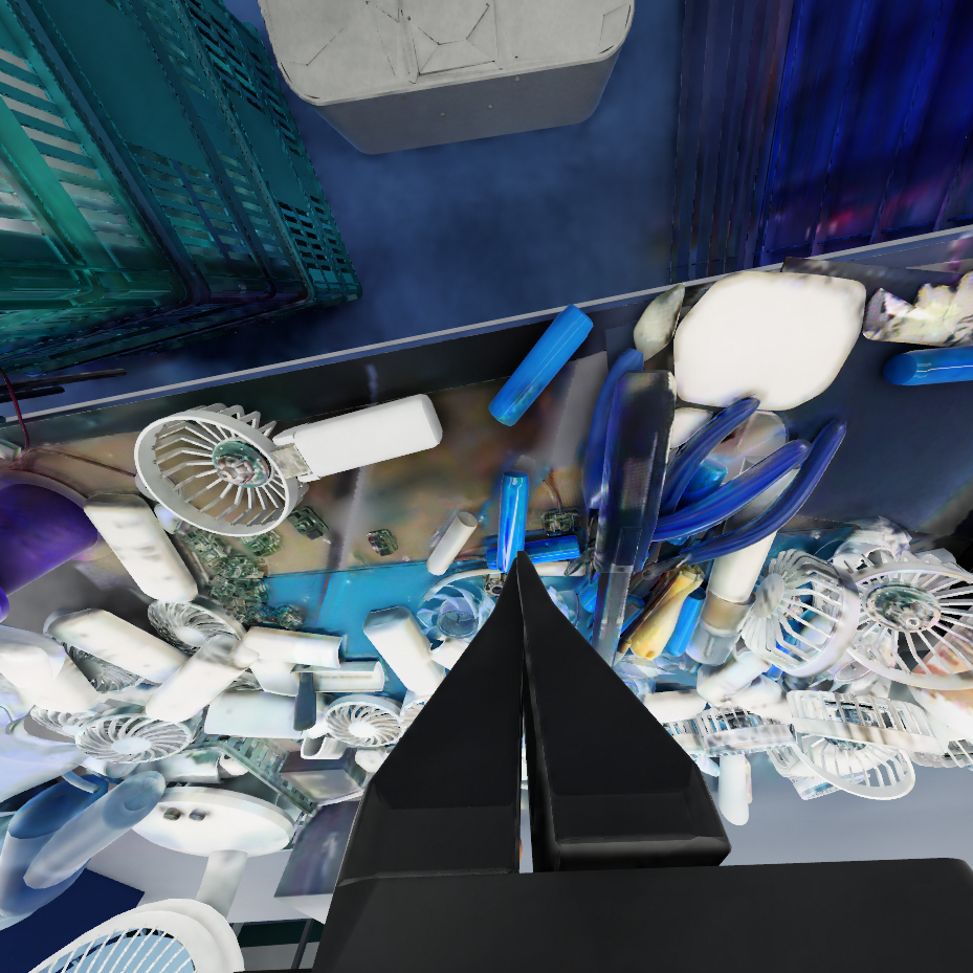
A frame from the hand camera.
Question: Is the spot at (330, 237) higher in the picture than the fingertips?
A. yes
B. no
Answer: A

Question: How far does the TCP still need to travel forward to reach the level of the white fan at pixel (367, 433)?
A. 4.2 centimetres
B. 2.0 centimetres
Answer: A

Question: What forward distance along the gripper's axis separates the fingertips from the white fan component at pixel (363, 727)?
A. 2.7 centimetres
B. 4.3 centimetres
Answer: B

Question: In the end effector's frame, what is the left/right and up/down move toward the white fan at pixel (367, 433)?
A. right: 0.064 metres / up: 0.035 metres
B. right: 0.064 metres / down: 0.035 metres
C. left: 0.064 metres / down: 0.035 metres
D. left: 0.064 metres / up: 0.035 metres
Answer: D

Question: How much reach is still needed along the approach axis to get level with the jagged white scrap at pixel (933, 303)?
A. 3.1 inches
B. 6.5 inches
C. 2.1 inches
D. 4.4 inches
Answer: C

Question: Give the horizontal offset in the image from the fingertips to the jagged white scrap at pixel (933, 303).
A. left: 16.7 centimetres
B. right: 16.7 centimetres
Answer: B

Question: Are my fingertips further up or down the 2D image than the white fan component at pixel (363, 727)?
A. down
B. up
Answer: B

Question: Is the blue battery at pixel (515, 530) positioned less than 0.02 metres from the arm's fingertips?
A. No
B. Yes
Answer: A

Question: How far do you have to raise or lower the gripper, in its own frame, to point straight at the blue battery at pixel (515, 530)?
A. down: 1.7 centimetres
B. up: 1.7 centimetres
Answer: A

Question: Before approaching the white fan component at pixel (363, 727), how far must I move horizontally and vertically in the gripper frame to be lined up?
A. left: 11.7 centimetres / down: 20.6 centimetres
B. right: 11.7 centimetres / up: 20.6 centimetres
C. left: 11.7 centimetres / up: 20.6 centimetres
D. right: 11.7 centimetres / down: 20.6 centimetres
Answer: A

